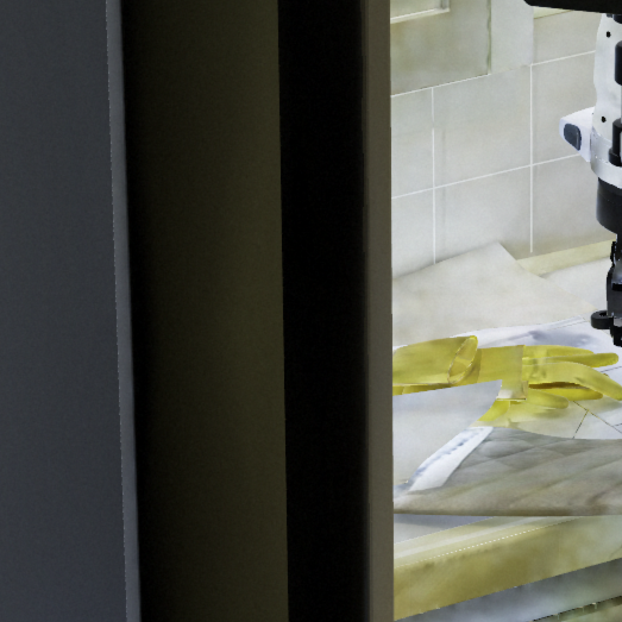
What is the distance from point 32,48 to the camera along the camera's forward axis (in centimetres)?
268.3

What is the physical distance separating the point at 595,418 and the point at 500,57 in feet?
1.223

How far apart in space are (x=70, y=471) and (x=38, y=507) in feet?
0.220

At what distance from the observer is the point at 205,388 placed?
2639 millimetres

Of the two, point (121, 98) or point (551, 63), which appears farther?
point (551, 63)

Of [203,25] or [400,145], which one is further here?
[400,145]

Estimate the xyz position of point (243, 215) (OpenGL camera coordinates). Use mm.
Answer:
(-39, 55, -2609)

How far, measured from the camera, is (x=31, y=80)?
2.695 meters

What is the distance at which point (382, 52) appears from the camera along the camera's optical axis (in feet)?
8.181

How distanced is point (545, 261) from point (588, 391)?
14.09 inches

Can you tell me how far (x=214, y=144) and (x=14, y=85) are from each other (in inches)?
7.44

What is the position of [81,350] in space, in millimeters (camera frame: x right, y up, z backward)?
(-138, -24, -2714)

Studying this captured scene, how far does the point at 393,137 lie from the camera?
451.5 cm

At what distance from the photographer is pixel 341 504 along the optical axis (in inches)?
103.64

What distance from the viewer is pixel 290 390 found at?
8.729ft

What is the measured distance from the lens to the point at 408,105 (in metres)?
4.511

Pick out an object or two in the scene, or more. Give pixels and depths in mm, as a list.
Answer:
- quilted cloth (545, 484): 4076 mm
